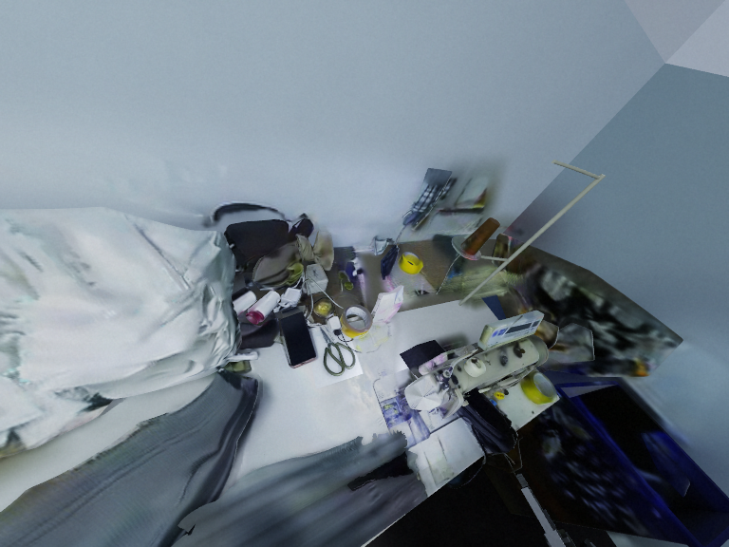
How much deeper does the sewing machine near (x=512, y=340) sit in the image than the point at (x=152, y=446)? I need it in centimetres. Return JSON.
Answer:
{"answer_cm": 23.9}
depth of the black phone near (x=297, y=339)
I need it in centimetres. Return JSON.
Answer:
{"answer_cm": 68.3}
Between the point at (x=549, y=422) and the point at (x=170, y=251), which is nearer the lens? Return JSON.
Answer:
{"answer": "point at (x=170, y=251)"}
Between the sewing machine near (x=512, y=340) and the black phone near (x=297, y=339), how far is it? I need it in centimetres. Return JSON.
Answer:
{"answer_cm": 65.2}
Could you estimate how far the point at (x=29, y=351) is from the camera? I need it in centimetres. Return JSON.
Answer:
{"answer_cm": 38.3}
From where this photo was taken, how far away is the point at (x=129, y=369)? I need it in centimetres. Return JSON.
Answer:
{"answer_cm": 45.5}
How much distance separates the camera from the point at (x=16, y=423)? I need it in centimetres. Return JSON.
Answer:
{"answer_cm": 39.8}
